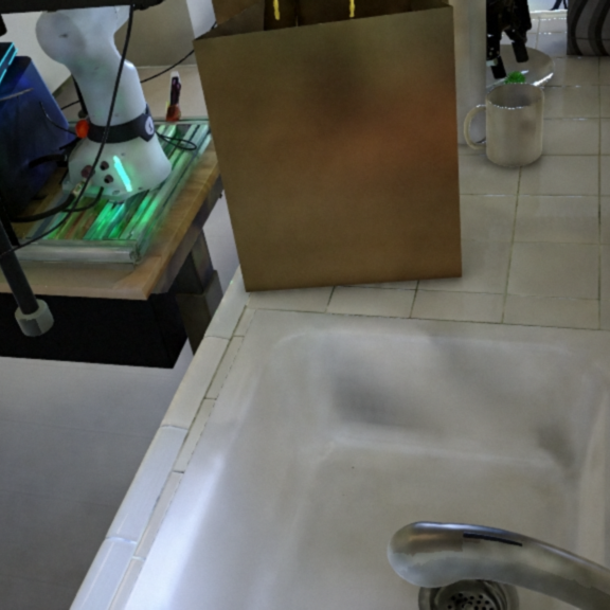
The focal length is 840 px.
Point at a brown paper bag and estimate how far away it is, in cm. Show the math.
Location: (362, 137)
Opposite edges: (214, 146), (457, 138)
Span in the image = sqrt((457 - 214)**2 + (146 - 138)**2) = 243 px
True span ~ 28.5 cm
Distance = focal length * true span / span in the image = 840 * 28.5 / 243 = 98.5 cm
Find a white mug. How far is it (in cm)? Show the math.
Location: (503, 103)
Opposite edges: (501, 165), (505, 83)
Span in the image = sqrt((505 - 501)**2 + (165 - 83)**2) = 82 px
True span ~ 12.3 cm
Distance = focal length * true span / span in the image = 840 * 12.3 / 82 = 126.0 cm
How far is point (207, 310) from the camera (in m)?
1.82
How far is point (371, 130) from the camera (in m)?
0.98
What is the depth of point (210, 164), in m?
1.77
